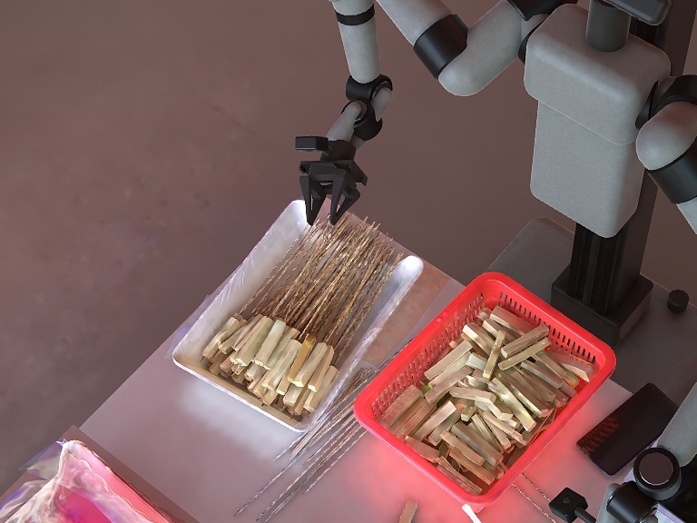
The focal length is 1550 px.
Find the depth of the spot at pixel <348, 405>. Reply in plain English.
Looking through the camera, the spot at pixel <348, 405> is about 2.52m away.
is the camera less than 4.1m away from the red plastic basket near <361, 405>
yes
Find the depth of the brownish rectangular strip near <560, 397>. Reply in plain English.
The distance between the lens and the brownish rectangular strip near <560, 397> is 2.43m.
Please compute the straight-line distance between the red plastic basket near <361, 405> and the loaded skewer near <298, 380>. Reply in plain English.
The segment joining the red plastic basket near <361, 405> and the loaded skewer near <298, 380> has a length of 0.12m.
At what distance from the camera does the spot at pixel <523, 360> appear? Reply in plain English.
The camera is separated from the spot at pixel <523, 360> by 2.47m.
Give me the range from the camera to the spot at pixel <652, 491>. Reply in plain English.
The spot at pixel <652, 491> has a depth from the camera of 2.13m.
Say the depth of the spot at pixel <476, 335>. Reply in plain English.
In this image, the depth of the spot at pixel <476, 335> is roughly 2.51m.
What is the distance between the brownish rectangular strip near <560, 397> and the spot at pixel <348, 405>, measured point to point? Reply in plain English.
In the real scene, the brownish rectangular strip near <560, 397> and the spot at pixel <348, 405> are separated by 0.35m, point to point.
